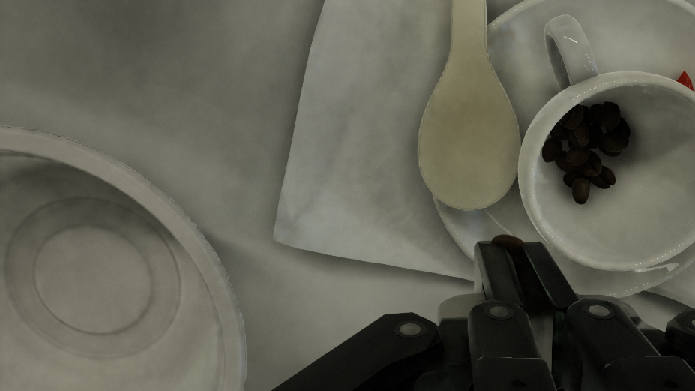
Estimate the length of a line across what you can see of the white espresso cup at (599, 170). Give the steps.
True size ≈ 6.1 cm
Opposite edges: (553, 246), (658, 75)
Apparent size = √((658 - 553)² + (246 - 75)²) = 201 px
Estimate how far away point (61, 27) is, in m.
0.233
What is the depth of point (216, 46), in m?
0.234
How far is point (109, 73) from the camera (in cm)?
23.7
